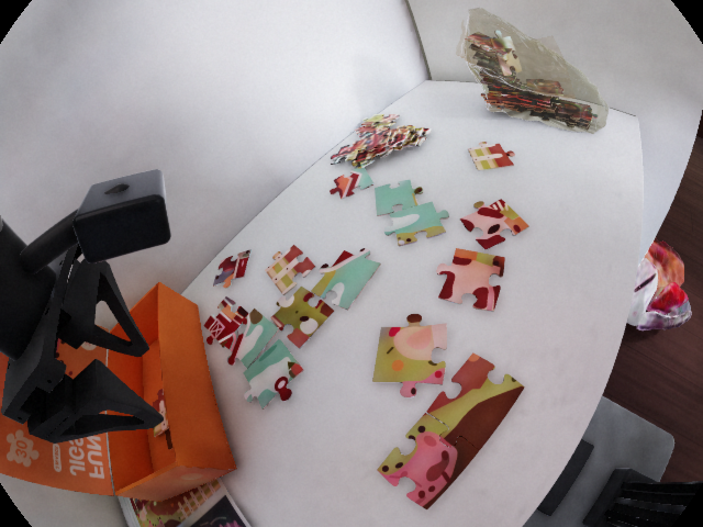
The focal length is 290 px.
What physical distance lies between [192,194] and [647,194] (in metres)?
0.78

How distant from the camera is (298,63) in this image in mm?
345

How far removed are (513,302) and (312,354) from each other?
171mm

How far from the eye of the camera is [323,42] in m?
0.35

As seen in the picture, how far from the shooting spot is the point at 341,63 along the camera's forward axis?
1.283ft

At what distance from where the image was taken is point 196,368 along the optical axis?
0.798 ft

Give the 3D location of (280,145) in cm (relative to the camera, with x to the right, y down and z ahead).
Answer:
(-10.5, -17.5, 39.0)

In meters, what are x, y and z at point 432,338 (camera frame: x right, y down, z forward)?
(0.061, 0.056, 0.204)

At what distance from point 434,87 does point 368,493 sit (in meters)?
0.65

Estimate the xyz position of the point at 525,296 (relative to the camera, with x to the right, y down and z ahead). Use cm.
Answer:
(13.7, 2.6, 19.5)

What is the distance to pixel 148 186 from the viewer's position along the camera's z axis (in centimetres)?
9.6

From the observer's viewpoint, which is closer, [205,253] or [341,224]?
[341,224]

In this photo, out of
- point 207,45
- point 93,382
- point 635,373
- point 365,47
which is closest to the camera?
point 93,382

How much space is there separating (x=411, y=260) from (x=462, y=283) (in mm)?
55

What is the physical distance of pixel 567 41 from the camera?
0.26 meters

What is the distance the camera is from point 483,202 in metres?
0.27

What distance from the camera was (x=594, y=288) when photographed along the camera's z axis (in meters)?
0.17

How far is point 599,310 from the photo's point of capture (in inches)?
6.35

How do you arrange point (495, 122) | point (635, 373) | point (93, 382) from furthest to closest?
1. point (635, 373)
2. point (495, 122)
3. point (93, 382)

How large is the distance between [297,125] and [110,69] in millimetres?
282

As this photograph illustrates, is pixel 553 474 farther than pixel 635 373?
No

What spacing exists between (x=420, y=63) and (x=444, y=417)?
0.65 meters
